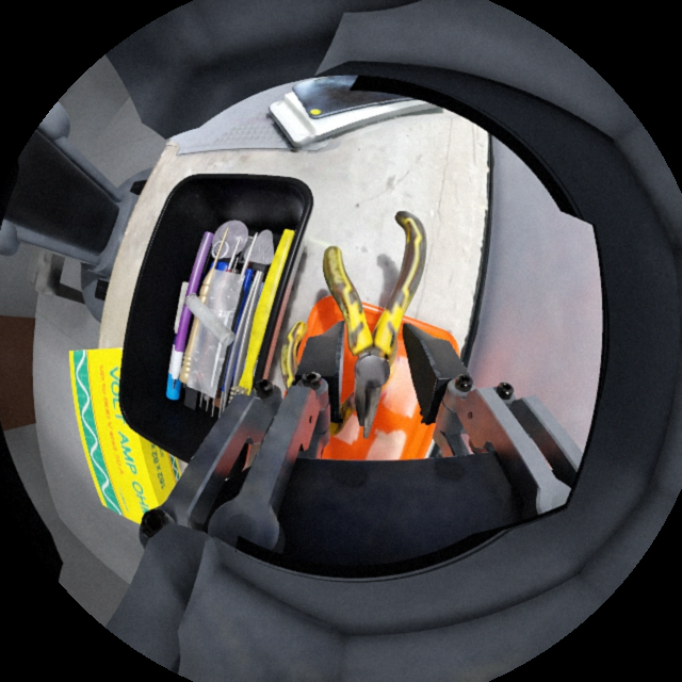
the white tray at pixel x=305, y=135 separation from fingertips (centimetres): 19.3
fingertip approach offset of point x=210, y=241 (centimetres): 5.6
TCP advance needed to reach point x=195, y=151 (centimetres): 14.5
end effector approach distance point x=320, y=327 (centimetres): 4.7
point x=320, y=327 offset from gripper (L/R) (centimetres; use signs: + is right): -3.4
fingertip aim correction toward point x=210, y=241 (centimetres; use signs: + is right and up): [-11.8, +4.5]
